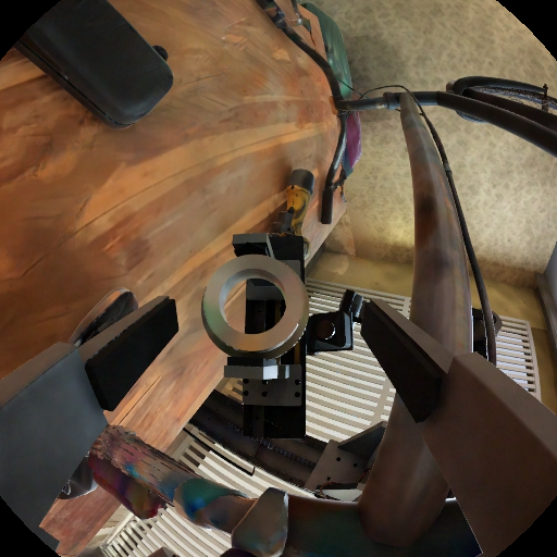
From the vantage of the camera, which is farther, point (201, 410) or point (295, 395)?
point (201, 410)

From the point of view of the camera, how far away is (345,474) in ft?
1.322

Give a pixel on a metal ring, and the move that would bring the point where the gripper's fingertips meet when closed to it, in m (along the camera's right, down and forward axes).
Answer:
(214, 312), offset (-0.018, -0.002, -0.002)

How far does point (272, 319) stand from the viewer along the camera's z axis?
0.563 feet

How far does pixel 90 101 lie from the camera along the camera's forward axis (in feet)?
0.417

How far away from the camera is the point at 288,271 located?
85 mm

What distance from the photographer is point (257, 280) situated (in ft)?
0.396

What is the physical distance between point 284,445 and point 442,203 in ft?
2.150

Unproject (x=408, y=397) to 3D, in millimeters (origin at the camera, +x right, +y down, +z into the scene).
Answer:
(29, 26, 44)

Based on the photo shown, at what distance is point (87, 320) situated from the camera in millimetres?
161

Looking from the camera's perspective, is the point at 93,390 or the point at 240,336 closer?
the point at 93,390

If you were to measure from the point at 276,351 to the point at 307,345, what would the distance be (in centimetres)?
9.8

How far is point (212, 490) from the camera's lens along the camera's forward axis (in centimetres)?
7.0

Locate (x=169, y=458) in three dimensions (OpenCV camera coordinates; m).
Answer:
(-0.056, 0.093, 0.093)

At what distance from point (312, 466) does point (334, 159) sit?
0.766 meters

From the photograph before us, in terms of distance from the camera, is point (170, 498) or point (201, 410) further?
point (201, 410)

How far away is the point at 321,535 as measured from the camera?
0.152 ft

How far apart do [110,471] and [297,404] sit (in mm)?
126
